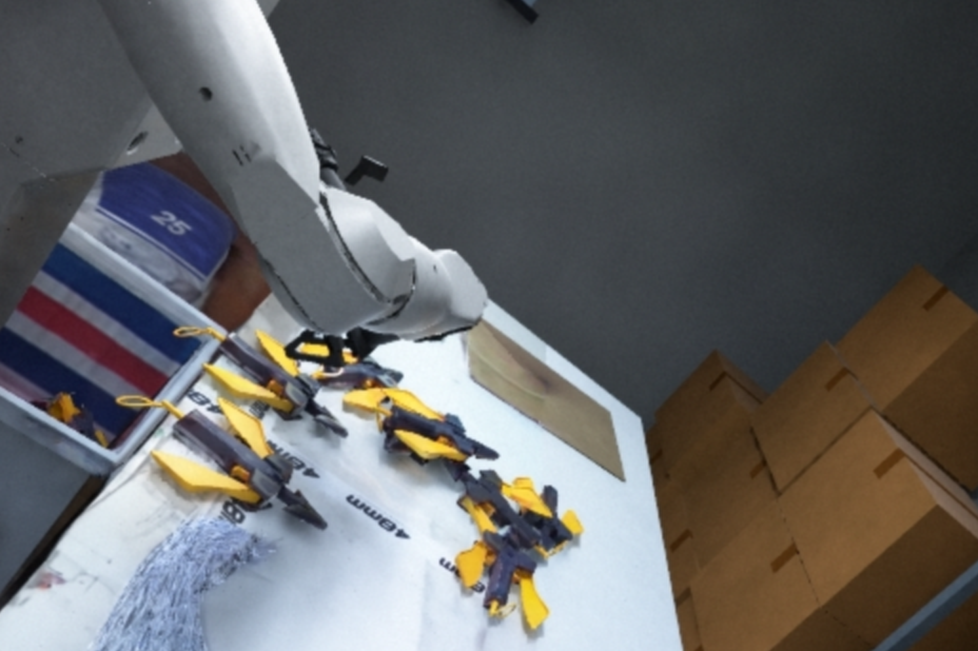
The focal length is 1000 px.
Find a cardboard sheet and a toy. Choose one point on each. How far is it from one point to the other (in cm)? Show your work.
Cardboard sheet: at (566, 400), depth ≈ 235.2 cm
Toy: at (432, 431), depth ≈ 158.9 cm
Gap across the image ≈ 21.0 cm
Depth gap = 235.2 - 158.9 = 76.3 cm
Distance = sqrt(gap across the image^2 + depth gap^2) = sqrt(21.0^2 + 76.3^2) = 79.1 cm
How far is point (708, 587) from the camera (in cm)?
297.8
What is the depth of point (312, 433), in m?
1.45
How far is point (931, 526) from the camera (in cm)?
238.2
